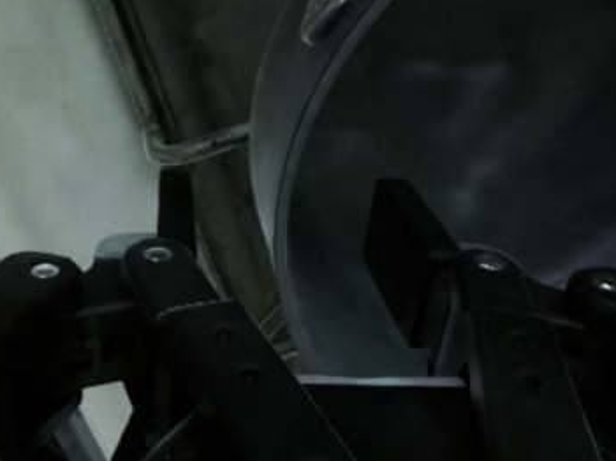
Query: How much lateral travel brings the tool tip in line with the spot at <282, 60>, in centimeters?
Result: 0.5 cm right.
Query: Gripper needs to go left or right to reach the spot at <433, 29>?
Result: Right.
Query: Would the hand remain short of the spot at <282, 60> following a 1 cm forward move along its axis? Reply YES or NO.
Result: YES.
